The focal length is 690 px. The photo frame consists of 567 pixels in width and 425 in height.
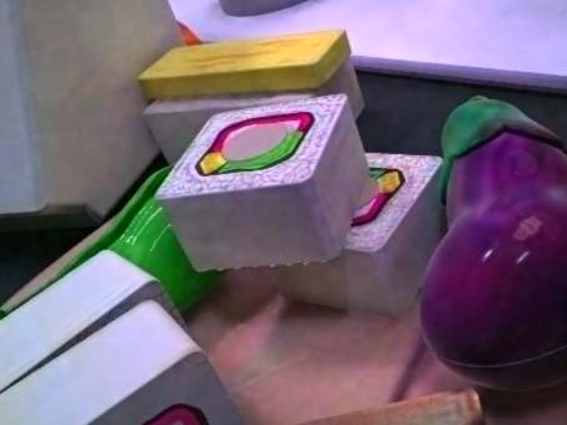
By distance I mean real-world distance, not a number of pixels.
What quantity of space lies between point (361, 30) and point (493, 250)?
0.213 meters

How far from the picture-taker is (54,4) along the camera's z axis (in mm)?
229

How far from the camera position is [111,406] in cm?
11.0

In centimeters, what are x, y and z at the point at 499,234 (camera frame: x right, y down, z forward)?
(3.6, 0.4, 11.3)

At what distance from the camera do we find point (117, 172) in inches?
9.75

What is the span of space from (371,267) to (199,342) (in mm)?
52

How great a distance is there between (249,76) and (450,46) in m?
0.083

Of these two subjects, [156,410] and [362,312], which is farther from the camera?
[362,312]

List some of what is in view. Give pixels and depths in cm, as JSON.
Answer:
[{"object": "white block", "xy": [261, 214], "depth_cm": 14.5}]

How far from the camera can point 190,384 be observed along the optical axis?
117 millimetres

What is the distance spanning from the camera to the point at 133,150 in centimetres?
25.6

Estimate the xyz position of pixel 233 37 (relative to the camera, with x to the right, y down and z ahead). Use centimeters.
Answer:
(-2.4, -8.6, 35.3)

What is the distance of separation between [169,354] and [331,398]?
0.145 feet

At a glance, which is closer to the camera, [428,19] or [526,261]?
[526,261]

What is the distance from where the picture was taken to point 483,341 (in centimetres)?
11.2

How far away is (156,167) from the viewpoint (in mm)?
275

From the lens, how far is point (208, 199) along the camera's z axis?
14.7 centimetres

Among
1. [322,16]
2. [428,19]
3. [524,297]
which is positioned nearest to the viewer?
[524,297]
